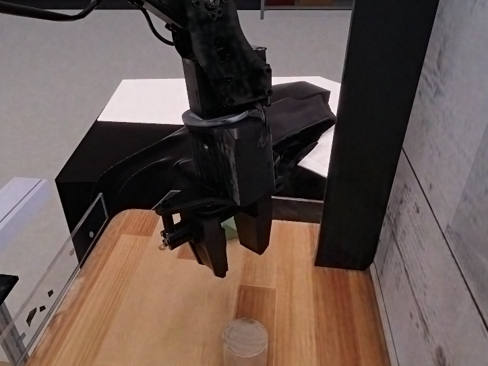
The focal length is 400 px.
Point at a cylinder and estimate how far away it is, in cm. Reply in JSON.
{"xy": [252, 335], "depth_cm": 25.6}
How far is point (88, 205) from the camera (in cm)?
58.4
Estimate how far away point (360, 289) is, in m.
0.323
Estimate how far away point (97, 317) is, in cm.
30.7
